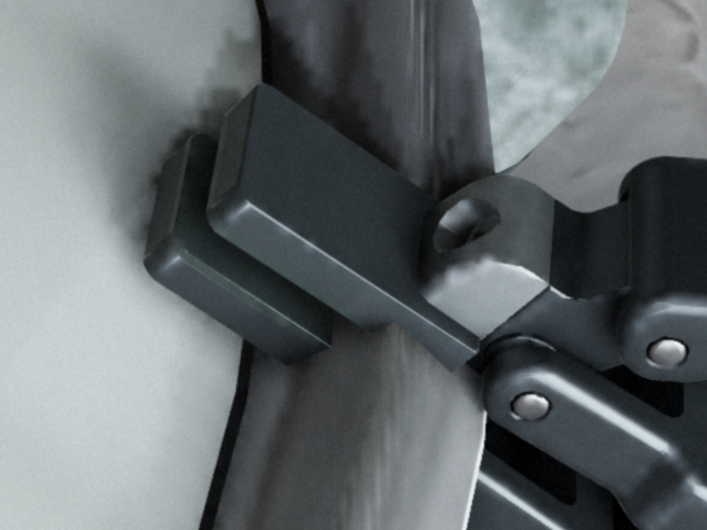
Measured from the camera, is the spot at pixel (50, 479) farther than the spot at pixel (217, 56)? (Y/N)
N
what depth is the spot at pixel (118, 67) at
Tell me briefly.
Roughly 372 millimetres from the viewpoint.
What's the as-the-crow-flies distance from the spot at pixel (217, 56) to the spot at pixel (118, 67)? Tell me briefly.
Close to 23 millimetres.
